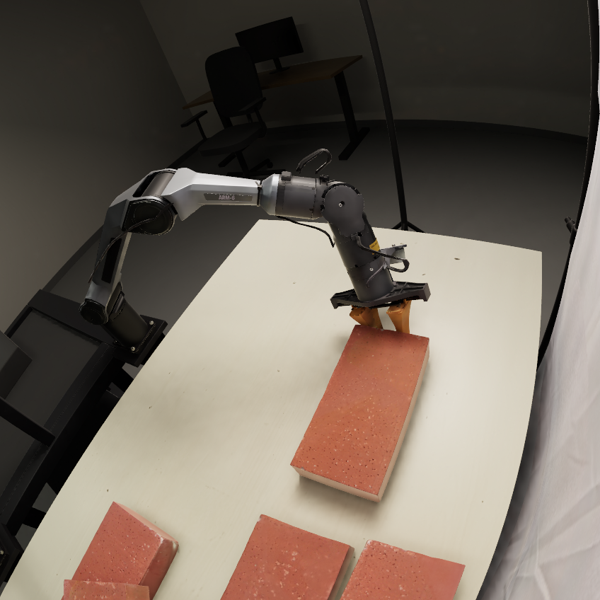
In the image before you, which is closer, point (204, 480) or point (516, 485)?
point (204, 480)

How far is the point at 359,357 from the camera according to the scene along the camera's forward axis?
0.512 m

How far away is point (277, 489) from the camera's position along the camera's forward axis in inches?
17.85

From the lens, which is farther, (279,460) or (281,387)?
(281,387)

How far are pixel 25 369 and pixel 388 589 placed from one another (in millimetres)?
1071

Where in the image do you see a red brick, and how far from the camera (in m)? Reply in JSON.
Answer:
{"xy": [373, 408], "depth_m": 0.450}

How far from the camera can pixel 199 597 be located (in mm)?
357

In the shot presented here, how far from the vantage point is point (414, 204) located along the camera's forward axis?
2098mm

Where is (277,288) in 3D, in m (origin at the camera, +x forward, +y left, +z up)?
(0.741, 0.047, 0.024)

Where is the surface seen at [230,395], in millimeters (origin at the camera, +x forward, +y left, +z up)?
(586, 118, -162)

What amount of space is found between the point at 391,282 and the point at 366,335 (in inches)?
3.47

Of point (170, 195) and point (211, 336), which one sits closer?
point (170, 195)

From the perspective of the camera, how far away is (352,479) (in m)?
0.391

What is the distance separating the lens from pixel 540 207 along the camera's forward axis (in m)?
1.795

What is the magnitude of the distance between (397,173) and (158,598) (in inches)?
53.88

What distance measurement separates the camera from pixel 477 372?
0.493 m

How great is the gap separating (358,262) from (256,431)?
0.296 m

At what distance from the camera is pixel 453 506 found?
37.4cm
